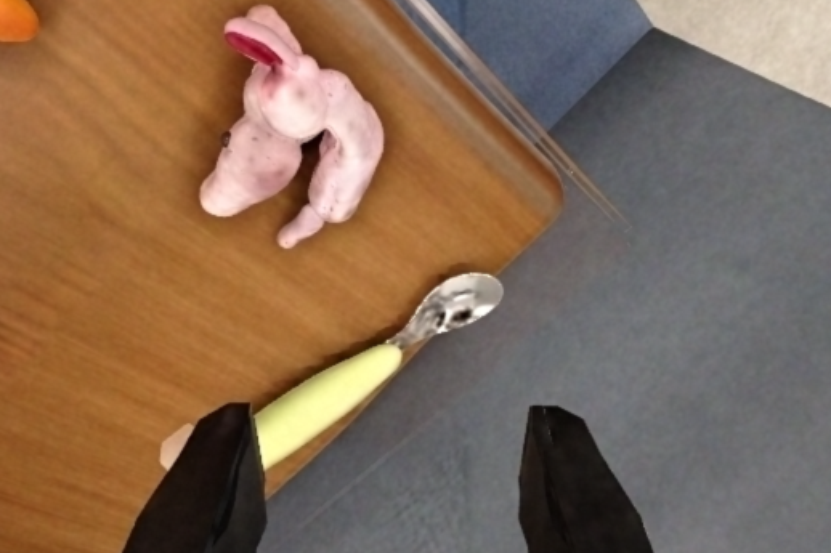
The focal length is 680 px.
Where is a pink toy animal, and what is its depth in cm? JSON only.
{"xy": [287, 96], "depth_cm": 18.7}
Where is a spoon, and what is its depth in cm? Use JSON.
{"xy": [480, 289], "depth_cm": 27.1}
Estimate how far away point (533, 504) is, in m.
0.126
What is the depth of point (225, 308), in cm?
25.8
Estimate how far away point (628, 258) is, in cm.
35.2
